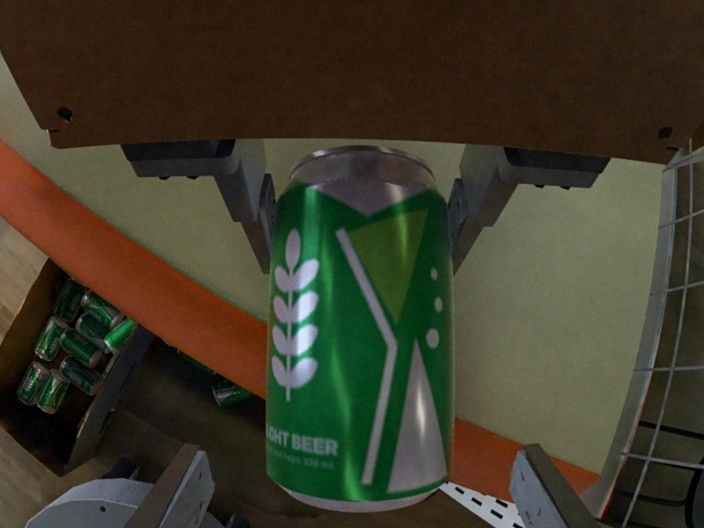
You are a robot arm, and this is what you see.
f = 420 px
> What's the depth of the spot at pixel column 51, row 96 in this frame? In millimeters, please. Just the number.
67
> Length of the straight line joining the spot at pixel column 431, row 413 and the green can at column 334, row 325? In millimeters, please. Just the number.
38
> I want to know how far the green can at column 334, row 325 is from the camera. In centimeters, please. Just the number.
11.2
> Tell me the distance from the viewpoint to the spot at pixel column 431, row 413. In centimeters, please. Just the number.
11.2
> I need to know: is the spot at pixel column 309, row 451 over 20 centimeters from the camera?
No
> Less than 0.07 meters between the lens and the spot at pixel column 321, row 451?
No
